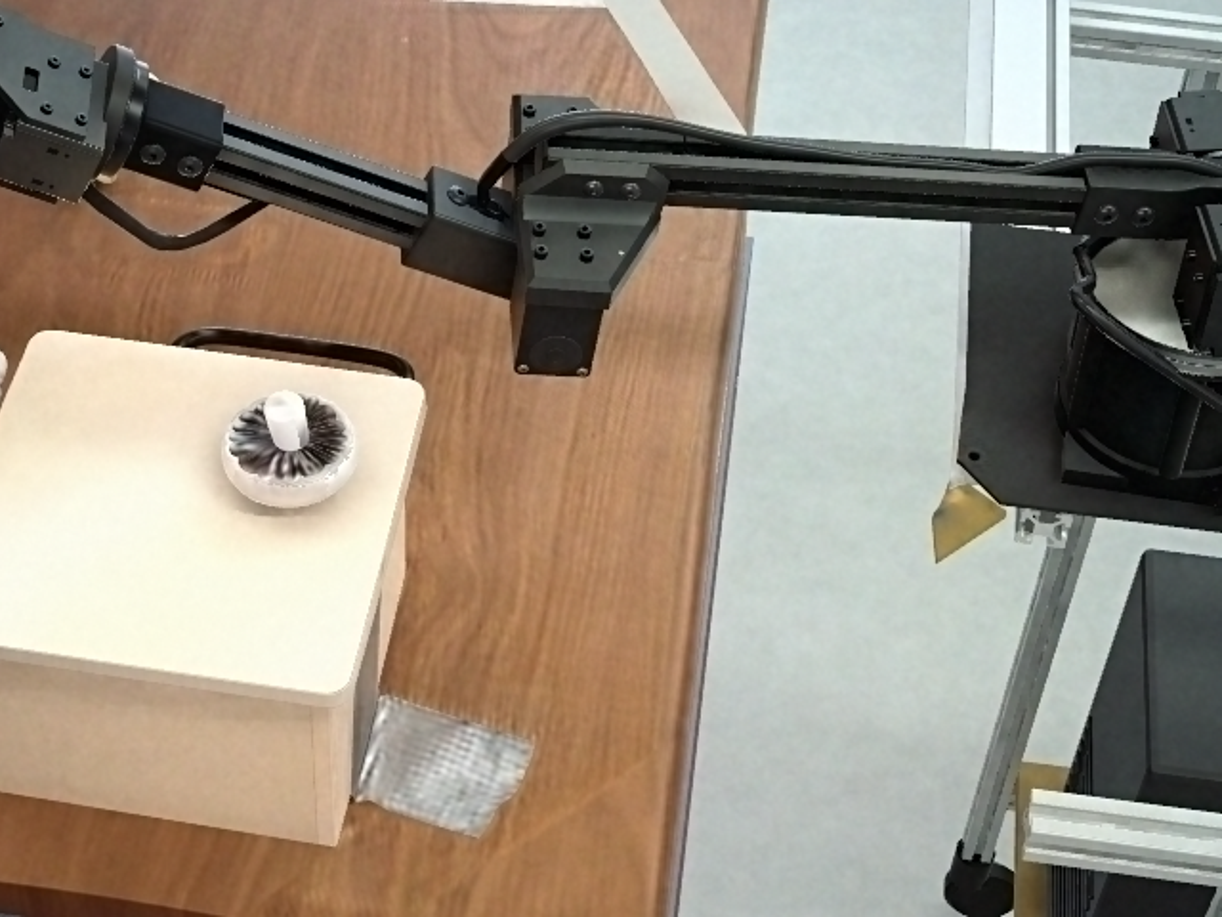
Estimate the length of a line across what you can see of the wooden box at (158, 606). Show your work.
Actual span ≈ 17.3 cm
Endpoints: (125, 811), (201, 349)
Apparent span = sqrt((201 - 125)^2 + (811 - 349)^2) = 468 px
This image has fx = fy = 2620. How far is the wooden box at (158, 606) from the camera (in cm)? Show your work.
Depth = focal length * actual span / apparent span = 2620 * 17.3 / 468 = 96.9 cm
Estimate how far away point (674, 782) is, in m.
0.99
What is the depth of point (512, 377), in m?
1.12
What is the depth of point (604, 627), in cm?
103.4
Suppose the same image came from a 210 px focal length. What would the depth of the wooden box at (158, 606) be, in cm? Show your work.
Depth = focal length * actual span / apparent span = 210 * 17.3 / 468 = 7.8 cm
